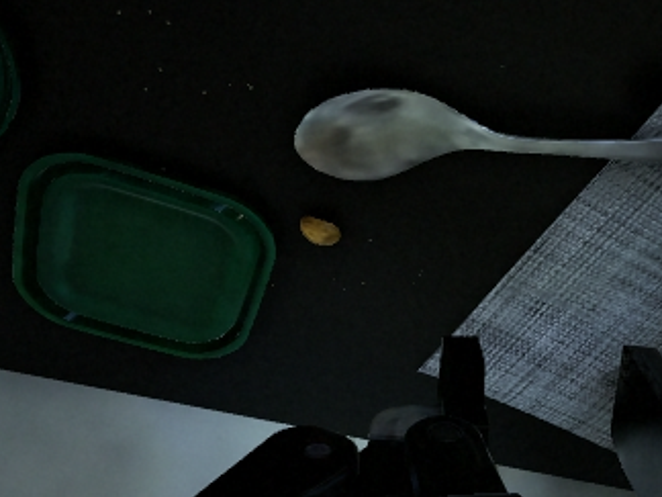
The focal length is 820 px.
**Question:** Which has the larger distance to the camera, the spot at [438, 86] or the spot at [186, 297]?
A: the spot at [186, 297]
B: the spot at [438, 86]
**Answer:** A

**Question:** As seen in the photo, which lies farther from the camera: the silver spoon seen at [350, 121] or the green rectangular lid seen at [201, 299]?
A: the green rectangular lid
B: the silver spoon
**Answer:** A

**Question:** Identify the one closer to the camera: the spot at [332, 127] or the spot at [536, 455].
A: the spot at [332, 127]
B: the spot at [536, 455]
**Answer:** A

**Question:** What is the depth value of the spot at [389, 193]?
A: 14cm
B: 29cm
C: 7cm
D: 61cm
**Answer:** B

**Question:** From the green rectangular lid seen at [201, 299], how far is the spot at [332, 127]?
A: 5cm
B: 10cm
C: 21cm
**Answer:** B

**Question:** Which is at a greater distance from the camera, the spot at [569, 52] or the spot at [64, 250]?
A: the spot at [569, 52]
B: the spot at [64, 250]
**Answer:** B

